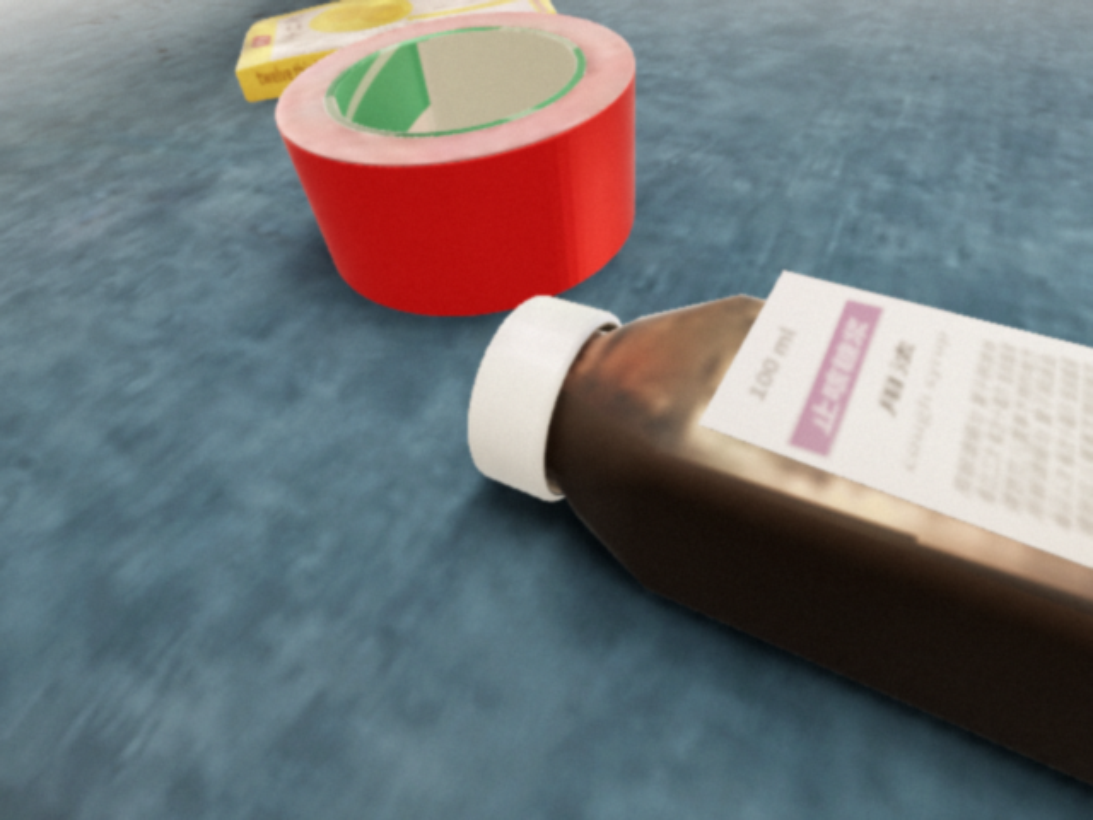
In reality, the red tape roll at (420, 178) is 0.090 metres wide.
